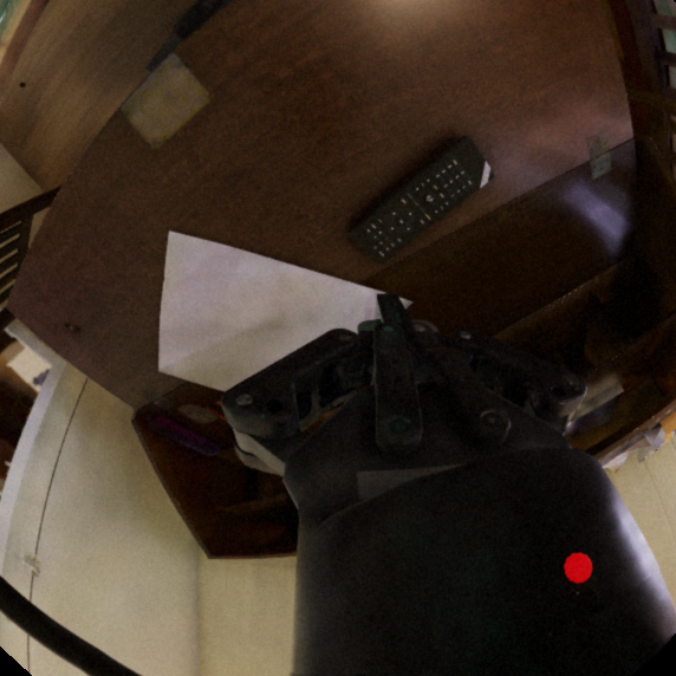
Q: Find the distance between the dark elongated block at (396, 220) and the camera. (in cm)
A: 30.9 centimeters.
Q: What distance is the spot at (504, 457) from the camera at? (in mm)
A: I'd say 43 millimeters.
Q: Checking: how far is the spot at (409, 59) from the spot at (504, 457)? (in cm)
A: Just about 32.2 centimeters.
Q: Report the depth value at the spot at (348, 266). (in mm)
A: Roughly 368 millimeters.
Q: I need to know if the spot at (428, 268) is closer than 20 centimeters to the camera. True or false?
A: False
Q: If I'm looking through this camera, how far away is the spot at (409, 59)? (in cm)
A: 21.0 centimeters or so.
